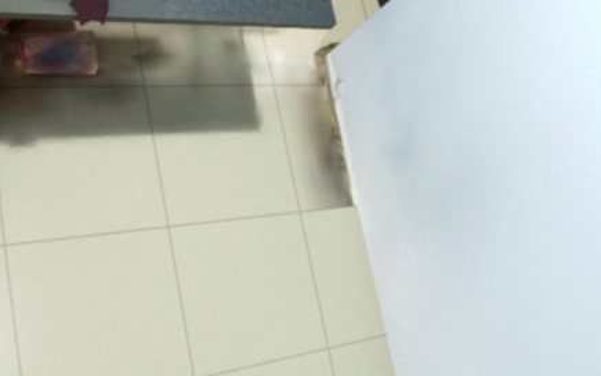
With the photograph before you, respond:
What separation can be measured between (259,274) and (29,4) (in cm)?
114.7

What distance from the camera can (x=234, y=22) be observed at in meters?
1.304

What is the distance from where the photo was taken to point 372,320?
2.254 meters

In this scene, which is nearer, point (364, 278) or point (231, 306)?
point (231, 306)

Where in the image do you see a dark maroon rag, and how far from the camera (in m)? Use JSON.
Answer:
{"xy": [87, 8], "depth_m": 1.172}

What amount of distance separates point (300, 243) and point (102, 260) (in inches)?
22.30

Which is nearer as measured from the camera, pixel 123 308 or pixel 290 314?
pixel 123 308

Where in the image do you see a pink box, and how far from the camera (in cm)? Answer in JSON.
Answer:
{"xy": [82, 46], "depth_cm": 203.4}

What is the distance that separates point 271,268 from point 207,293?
0.203 metres

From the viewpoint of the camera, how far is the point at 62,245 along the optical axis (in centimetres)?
191.1

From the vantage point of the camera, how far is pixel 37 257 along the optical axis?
1877 mm

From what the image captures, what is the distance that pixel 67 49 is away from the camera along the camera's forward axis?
6.603ft

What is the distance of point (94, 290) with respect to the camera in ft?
6.284

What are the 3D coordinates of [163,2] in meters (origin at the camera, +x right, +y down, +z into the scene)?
(-0.223, -0.304, 1.246)

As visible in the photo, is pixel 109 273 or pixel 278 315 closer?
pixel 109 273

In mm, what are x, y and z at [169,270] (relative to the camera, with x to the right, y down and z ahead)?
(-344, 216, 2015)

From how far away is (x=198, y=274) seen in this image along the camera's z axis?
6.719 ft

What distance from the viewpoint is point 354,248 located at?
229.4cm

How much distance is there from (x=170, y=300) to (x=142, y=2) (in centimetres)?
97.1
